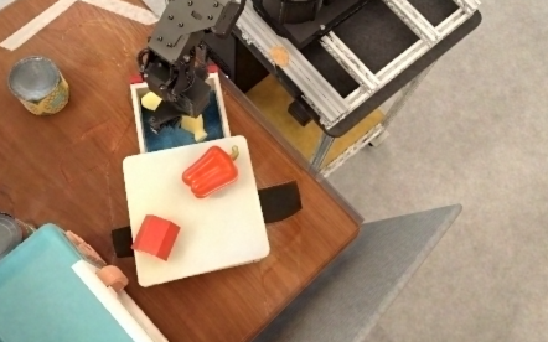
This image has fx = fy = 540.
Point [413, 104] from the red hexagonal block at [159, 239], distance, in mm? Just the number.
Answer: 1135
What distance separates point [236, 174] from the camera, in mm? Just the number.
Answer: 610
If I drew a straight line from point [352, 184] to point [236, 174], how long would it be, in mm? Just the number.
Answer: 896
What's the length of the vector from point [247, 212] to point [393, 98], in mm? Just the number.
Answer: 1024
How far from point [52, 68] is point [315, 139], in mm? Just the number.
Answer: 717
